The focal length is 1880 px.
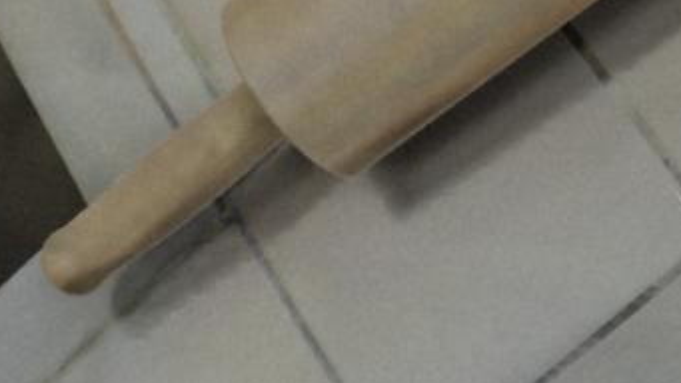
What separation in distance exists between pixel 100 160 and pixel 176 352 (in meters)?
0.071

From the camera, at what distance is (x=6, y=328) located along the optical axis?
591mm

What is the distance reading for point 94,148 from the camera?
59.2 centimetres

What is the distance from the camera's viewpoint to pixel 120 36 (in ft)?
1.957

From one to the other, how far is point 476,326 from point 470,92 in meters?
0.063

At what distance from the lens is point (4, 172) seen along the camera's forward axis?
72.84 inches

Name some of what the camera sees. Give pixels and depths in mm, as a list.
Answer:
- wooden rolling pin (388, 64): 485 mm

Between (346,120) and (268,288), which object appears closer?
(346,120)

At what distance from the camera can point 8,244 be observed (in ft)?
5.992

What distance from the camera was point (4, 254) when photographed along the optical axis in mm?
1826

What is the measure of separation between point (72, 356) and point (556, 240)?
0.163m

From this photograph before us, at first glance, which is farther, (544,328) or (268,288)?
(268,288)

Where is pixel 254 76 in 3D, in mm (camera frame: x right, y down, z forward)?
(-22, -30, 493)

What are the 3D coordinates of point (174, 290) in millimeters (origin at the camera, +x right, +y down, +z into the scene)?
(-49, 29, 562)

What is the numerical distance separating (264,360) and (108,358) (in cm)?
5.6

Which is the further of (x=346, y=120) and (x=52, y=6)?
(x=52, y=6)

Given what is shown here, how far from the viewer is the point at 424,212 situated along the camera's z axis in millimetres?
523

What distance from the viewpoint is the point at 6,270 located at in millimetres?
1820
